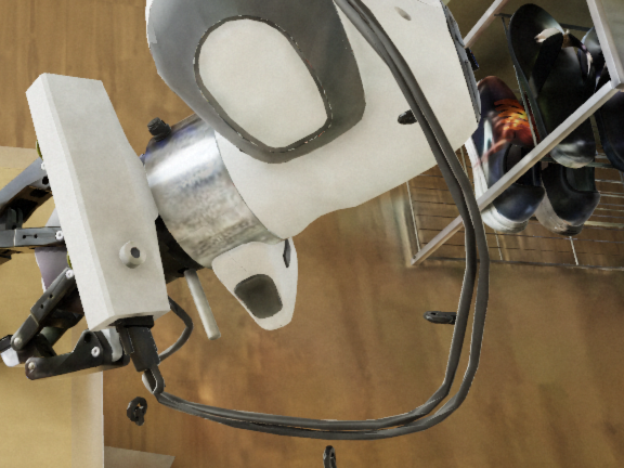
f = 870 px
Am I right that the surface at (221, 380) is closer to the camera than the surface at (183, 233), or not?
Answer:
no
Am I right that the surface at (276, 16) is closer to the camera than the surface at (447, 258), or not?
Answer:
yes
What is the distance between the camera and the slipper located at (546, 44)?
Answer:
approx. 1.40m
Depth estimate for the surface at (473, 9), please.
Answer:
approx. 1.56m
